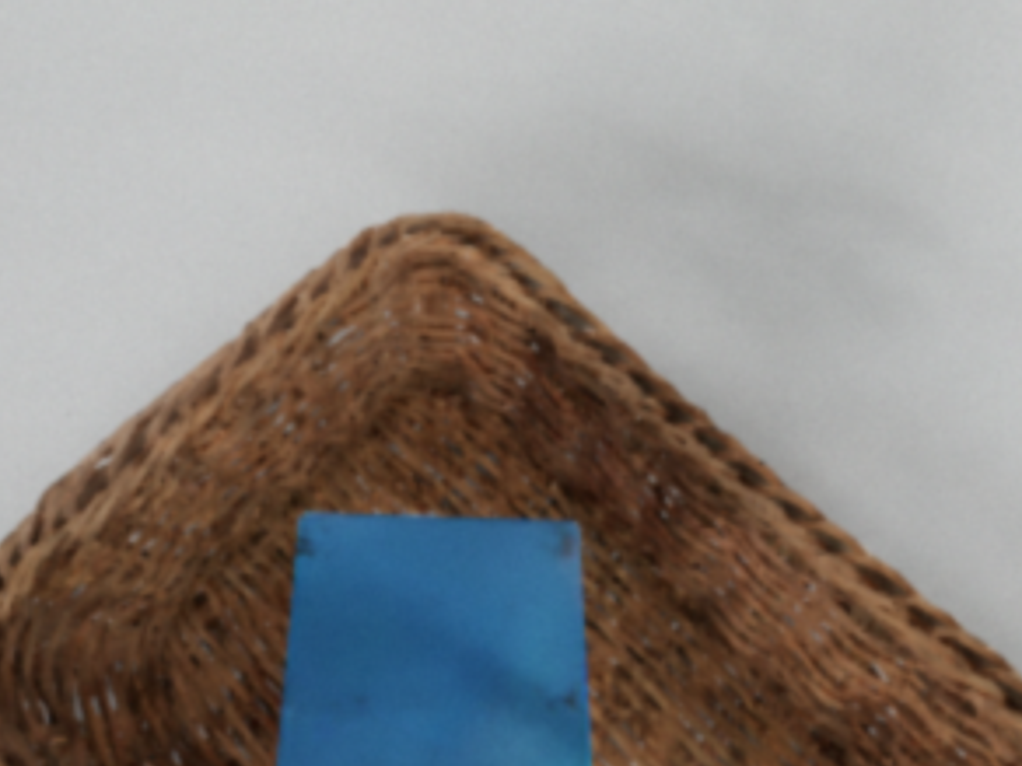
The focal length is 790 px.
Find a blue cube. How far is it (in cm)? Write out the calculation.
Position in the image: (397, 652)
Edge pixels: (284, 674), (587, 681)
Apparent size = sqrt((587 - 284)^2 + (681 - 674)^2) = 303 px
Actual size ≈ 5.0 cm
Distance = focal length * actual size / apparent size = 790 * 5.0 / 303 = 13.0 cm
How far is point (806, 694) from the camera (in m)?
0.21
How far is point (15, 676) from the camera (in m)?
0.20
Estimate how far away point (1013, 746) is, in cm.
18.0
